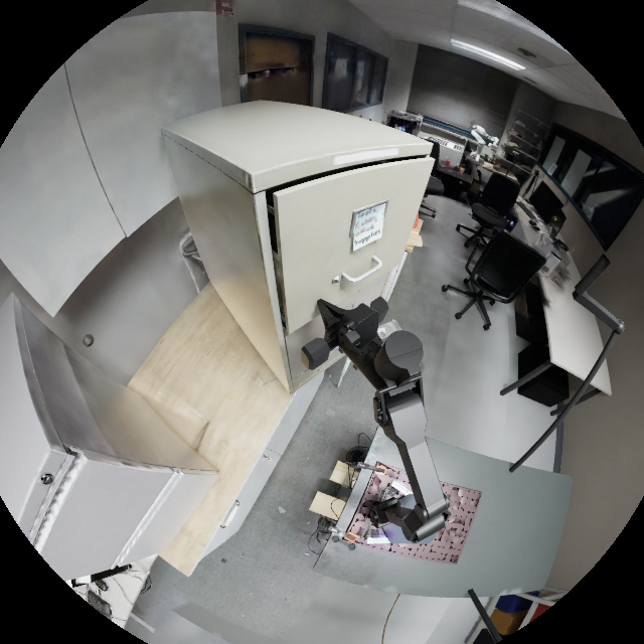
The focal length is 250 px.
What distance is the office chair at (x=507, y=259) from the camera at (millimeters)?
about 1586 millimetres
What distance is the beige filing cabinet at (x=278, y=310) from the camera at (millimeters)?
about 456 millimetres
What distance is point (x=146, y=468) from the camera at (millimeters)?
about 320 millimetres
